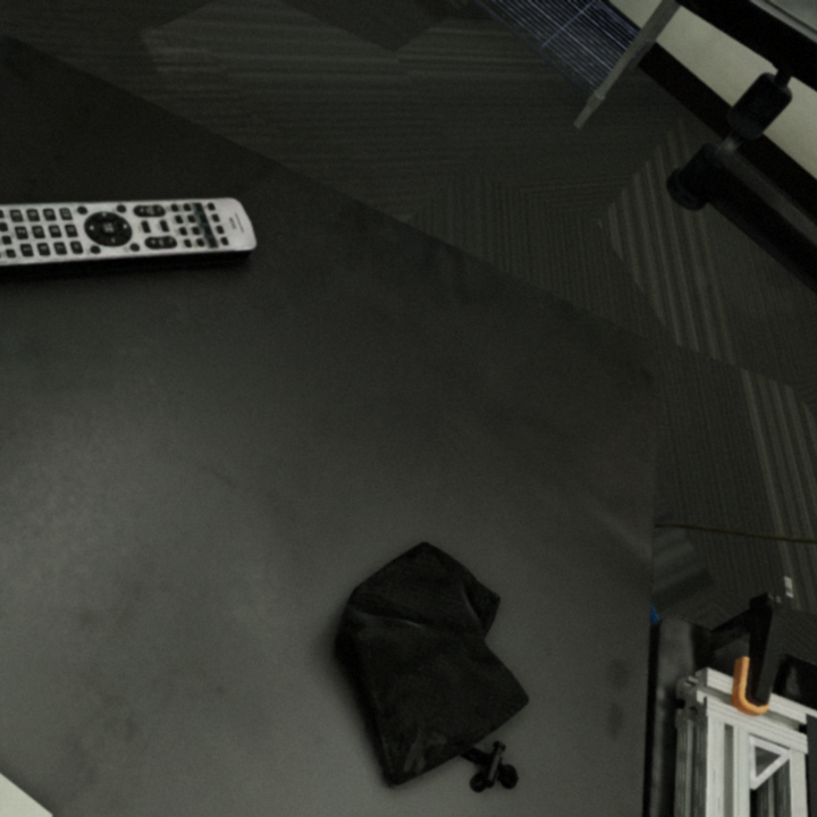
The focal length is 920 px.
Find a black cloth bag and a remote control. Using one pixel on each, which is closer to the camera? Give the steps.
Black cloth bag: pixel (429, 637), depth ~ 56.8 cm
Remote control: pixel (186, 222), depth ~ 64.7 cm
Depths: 56.8 < 64.7
Closer: black cloth bag
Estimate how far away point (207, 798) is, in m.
0.49
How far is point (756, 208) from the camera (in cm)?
59.8
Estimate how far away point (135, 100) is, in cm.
71.1
